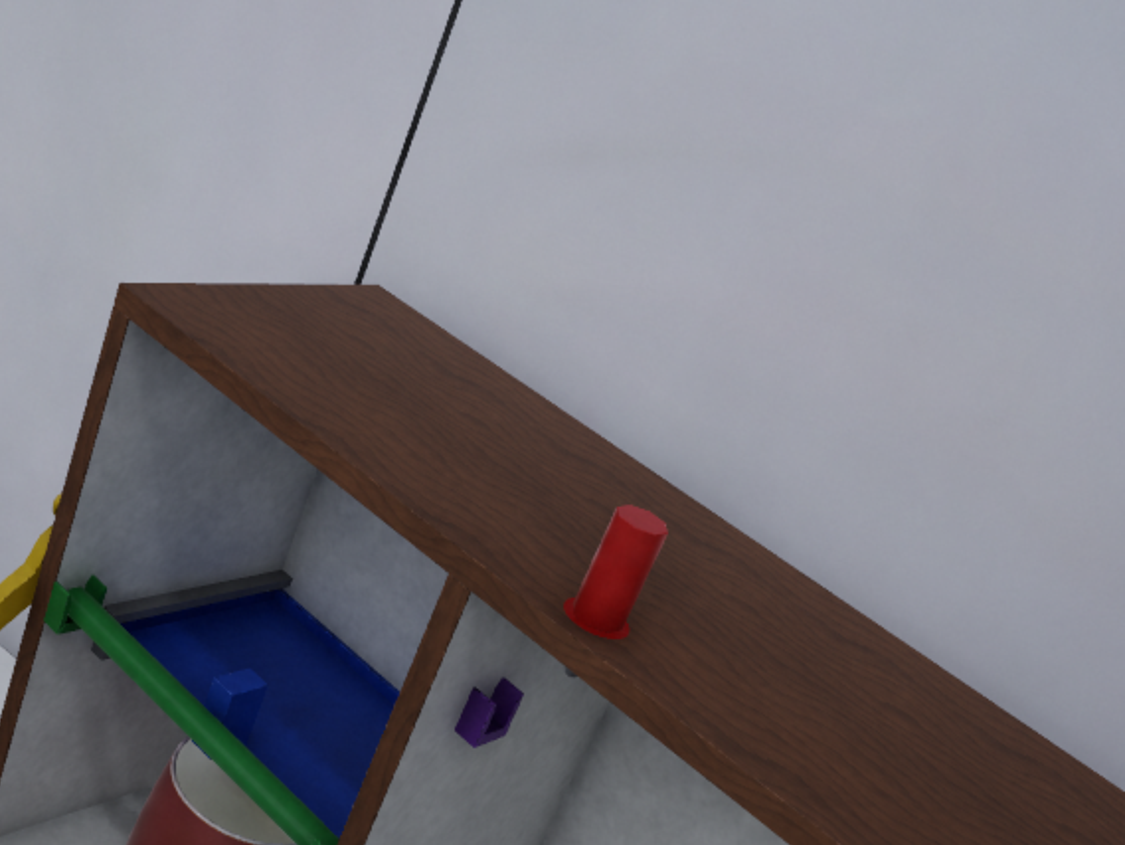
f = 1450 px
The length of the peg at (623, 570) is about 3.9 cm.
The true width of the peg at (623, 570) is 1.7 cm.
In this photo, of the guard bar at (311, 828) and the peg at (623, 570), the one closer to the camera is the peg.
